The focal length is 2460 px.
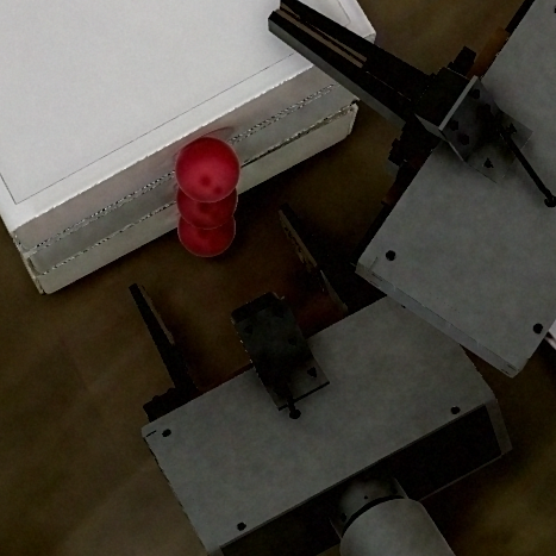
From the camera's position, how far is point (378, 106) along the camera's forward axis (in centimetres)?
107.1

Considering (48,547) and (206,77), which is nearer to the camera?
(206,77)

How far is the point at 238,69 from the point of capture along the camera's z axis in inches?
42.79

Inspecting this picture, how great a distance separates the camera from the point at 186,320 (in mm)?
1298

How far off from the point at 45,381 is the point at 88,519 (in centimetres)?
7.6

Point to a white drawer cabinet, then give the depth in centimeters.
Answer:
(61, 51), 108.6 centimeters

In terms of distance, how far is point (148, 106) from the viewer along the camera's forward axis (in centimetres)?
108.4

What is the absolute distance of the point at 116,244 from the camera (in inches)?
49.38

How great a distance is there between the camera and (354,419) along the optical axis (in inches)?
44.51

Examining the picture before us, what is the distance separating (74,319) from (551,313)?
0.340 m

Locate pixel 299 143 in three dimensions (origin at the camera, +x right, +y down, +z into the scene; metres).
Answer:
(0.011, -0.068, 1.252)

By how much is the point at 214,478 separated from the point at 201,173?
0.464 ft

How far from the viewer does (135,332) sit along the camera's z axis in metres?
1.296

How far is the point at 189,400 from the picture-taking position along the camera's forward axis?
1.168 m

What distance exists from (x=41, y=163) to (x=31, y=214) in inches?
0.92

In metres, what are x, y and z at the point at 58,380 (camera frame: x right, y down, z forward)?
(-0.115, 0.054, 1.291)
